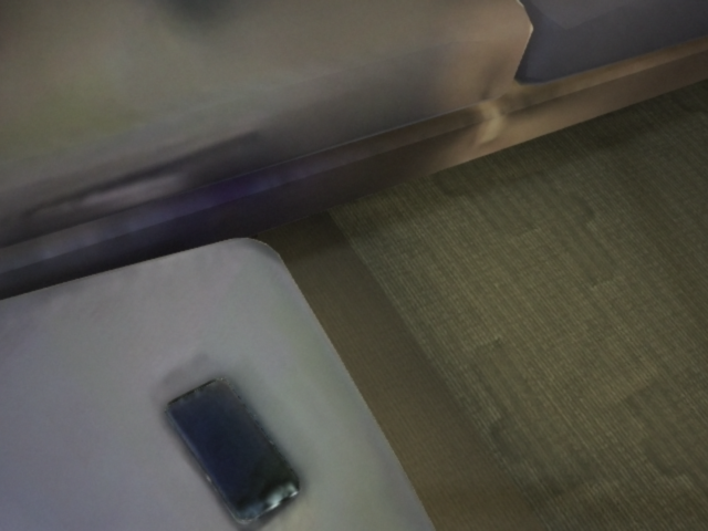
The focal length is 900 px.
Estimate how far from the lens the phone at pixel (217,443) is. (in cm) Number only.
94

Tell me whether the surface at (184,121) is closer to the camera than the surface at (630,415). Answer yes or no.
yes

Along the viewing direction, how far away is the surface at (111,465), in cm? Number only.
91

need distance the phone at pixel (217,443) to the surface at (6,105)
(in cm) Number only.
54

